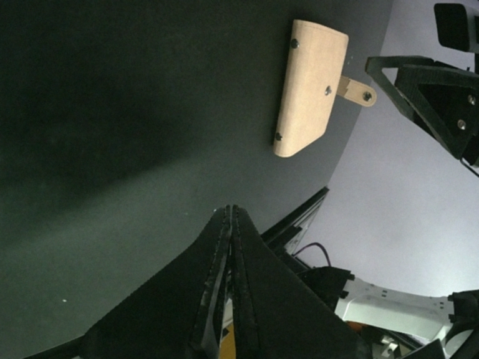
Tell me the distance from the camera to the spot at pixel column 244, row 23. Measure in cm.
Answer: 8.8 centimeters.
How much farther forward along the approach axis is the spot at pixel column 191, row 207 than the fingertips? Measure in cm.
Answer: 3.4 centimeters.
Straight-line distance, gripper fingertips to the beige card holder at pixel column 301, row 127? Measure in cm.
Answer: 9.7 centimeters.
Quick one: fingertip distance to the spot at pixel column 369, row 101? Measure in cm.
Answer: 17.7 centimeters.
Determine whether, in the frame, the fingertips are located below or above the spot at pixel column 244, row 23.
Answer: Below.
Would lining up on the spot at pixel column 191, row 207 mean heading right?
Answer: No.
